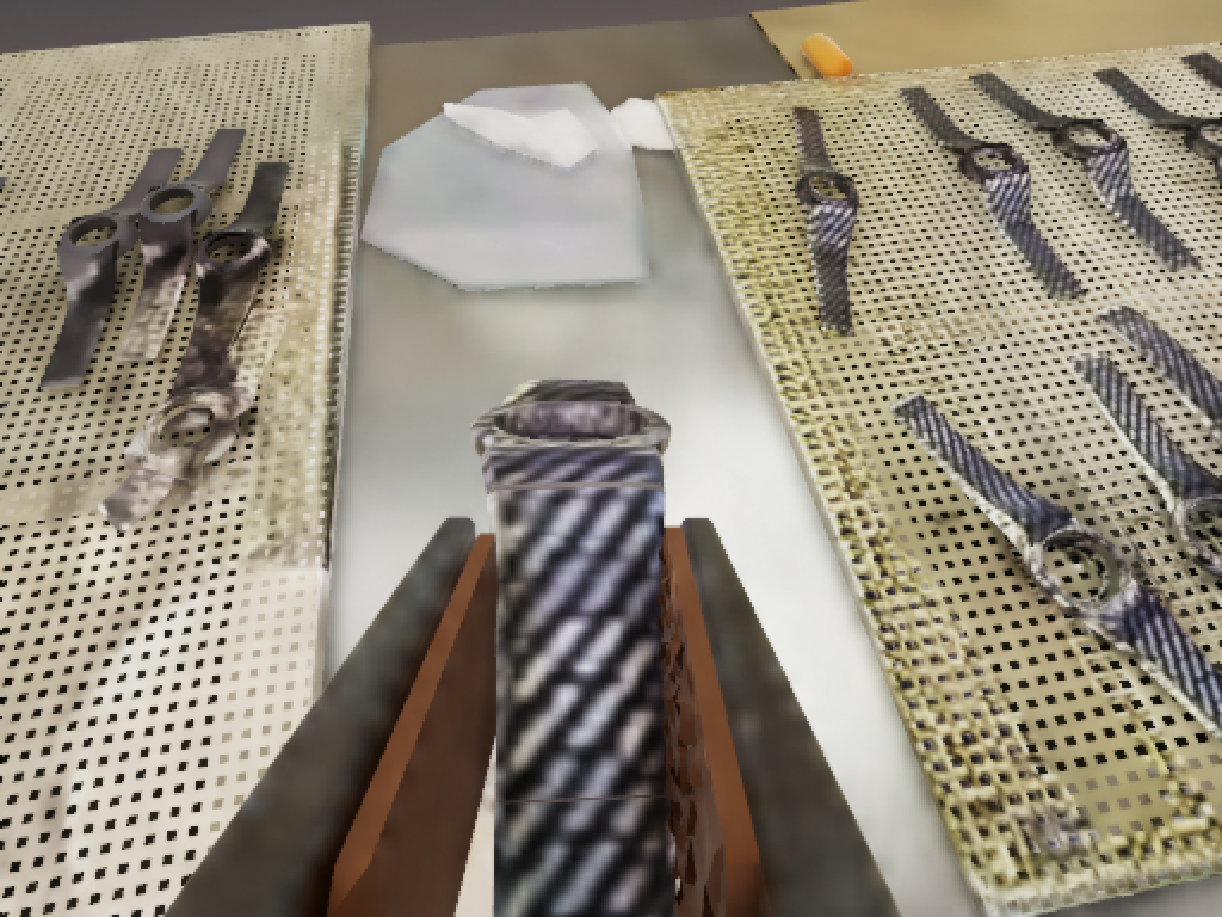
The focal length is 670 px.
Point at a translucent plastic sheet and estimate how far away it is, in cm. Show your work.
Pixel: (485, 225)
Opposite edges: (372, 194), (639, 181)
Size in pixels = √((639 − 372)² + (194 − 181)²) = 267 px
True size ≈ 16.8 cm
Depth = focal length × true size / size in pixels = 670 × 16.8 / 267 = 42.2 cm
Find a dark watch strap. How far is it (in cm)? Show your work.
Pixel: (223, 292)
Opposite edges: (195, 264), (254, 290)
Size in pixels = √((254 − 195)² + (290 − 264)²) = 64 px
True size ≈ 3.3 cm
Depth = focal length × true size / size in pixels = 670 × 3.3 / 64 = 34.5 cm
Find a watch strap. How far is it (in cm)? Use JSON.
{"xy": [137, 502], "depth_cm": 28.9}
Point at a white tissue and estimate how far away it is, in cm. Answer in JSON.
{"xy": [571, 139], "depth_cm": 44.1}
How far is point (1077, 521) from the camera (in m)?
0.282
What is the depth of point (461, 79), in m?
0.498
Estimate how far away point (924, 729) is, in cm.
24.1
